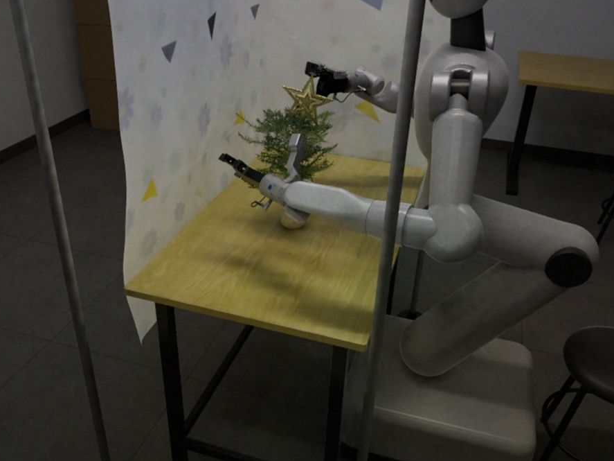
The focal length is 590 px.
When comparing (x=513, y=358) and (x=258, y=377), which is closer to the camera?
(x=513, y=358)

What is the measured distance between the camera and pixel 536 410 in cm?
210.9

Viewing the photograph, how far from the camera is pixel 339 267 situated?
1526 mm

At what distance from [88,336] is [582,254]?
1843 millimetres

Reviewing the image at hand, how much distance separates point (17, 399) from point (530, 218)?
1799 millimetres

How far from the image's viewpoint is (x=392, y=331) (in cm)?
202.2

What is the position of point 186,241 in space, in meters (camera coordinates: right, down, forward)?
(-0.330, 0.030, 1.612)

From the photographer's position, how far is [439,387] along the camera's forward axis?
1798 millimetres

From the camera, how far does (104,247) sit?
2.94 m

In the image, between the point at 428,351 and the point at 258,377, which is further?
the point at 258,377

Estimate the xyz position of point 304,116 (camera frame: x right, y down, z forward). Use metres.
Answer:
(-0.007, -0.299, 1.541)

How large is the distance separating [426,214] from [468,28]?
0.47 meters

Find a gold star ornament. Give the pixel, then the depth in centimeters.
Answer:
[301,97], 151.7 centimeters

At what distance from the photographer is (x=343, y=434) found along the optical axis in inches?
70.99

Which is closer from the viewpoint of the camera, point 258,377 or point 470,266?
point 258,377

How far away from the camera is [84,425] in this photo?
198.2 centimetres

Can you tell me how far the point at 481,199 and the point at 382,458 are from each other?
2.747 ft

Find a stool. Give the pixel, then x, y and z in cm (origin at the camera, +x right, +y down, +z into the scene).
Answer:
(613,353), at (88.3, 35.3, 168.9)

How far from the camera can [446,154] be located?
117.8cm
